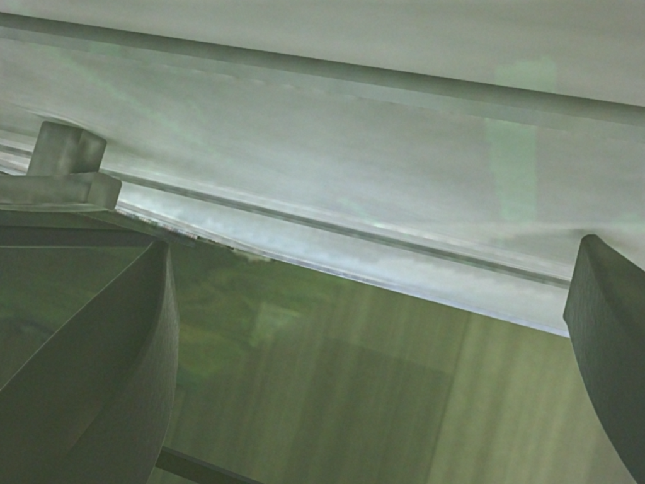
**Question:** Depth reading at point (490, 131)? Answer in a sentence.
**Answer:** The camera sees point (490, 131) at a depth of 75 mm.

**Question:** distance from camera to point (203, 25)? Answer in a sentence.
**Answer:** In this image, the depth of point (203, 25) is roughly 75 mm.

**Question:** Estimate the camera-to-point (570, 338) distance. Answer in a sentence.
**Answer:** Point (570, 338) has a depth from the camera of 117 mm.

